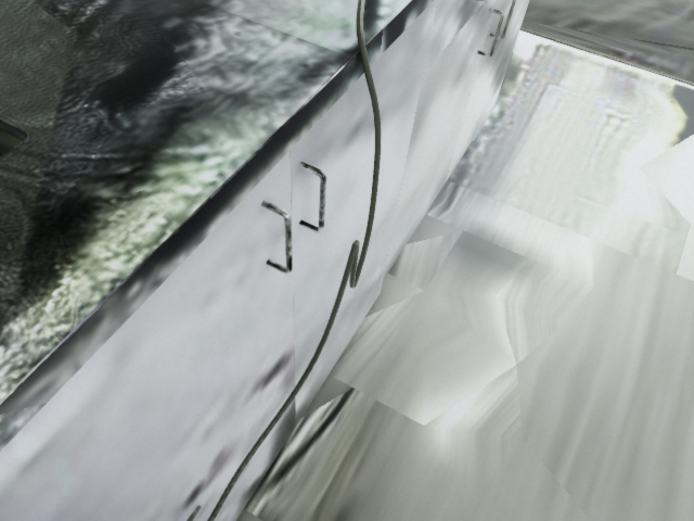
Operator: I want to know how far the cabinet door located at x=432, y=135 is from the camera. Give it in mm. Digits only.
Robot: 1207
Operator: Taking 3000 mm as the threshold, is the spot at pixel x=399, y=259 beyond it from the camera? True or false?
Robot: False.
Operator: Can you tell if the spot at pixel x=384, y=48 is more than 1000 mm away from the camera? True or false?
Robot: False.
